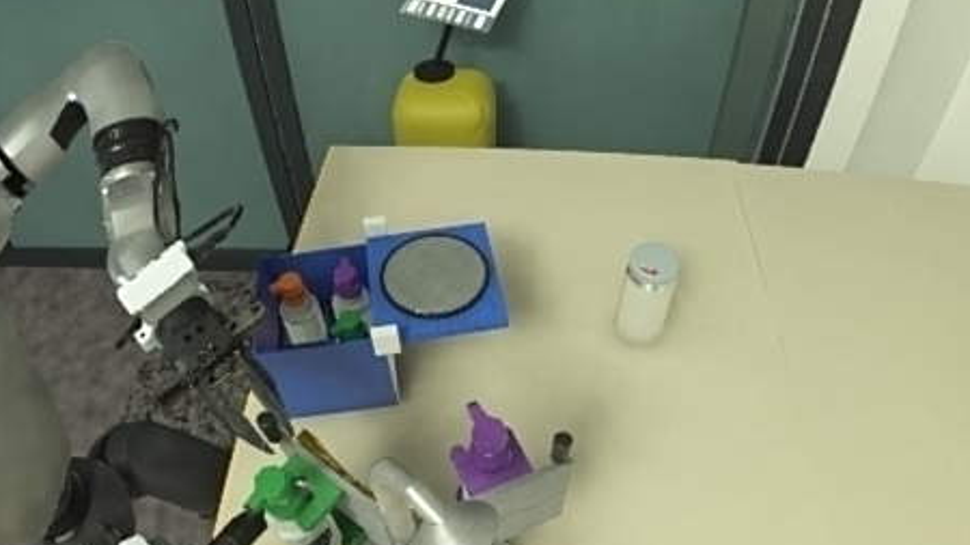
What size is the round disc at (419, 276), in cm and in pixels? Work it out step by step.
True span ≈ 10.3 cm
Endpoints: (379, 276), (489, 276)
Span in pixels = 489 - 379 = 110 px
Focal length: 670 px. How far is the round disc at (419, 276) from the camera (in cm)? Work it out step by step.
Depth = focal length × true span / span in pixels = 670 × 10.3 / 110 = 62.7 cm
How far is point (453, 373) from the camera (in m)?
0.693
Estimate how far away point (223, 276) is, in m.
1.802
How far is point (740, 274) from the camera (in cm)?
79.0
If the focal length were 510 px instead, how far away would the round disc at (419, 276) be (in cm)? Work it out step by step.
Depth = focal length × true span / span in pixels = 510 × 10.3 / 110 = 47.8 cm
